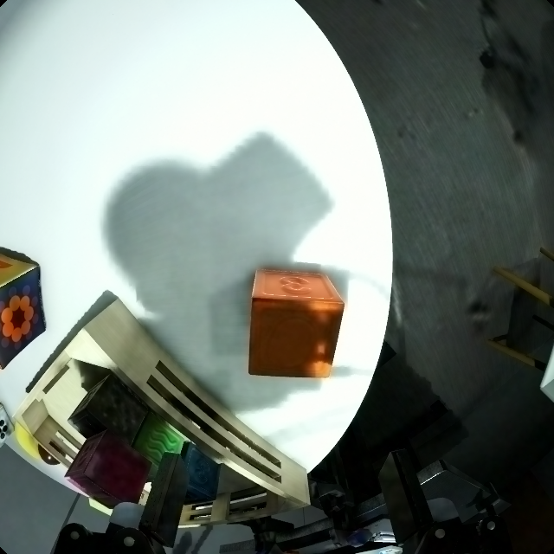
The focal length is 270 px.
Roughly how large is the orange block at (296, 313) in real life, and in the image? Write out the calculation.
True span: about 7.3 cm
Endpoints: (293, 377), (299, 272)
Apparent span = sqrt((299 - 293)^2 + (377 - 272)^2) = 105 px
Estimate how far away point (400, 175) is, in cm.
84.7
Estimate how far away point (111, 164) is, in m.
0.166
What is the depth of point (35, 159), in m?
0.157
